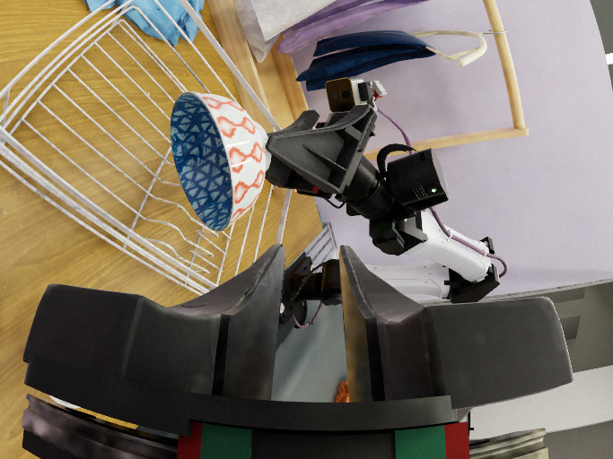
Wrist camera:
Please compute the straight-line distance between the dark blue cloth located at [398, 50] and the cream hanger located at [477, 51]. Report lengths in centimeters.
Roughly 19.5 centimeters in a straight line.

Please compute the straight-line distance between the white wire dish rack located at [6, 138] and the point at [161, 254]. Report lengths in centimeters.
Roughly 18.0 centimeters in a straight line.

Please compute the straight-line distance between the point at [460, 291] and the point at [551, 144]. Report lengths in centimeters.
Roughly 50.8 centimeters in a straight line.

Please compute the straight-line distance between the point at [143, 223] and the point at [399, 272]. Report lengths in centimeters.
Roughly 46.3 centimeters in a straight line.

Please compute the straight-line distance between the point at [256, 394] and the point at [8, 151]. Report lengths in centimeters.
Roughly 27.1 centimeters in a straight line.

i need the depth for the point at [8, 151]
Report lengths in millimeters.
170 millimeters or so.

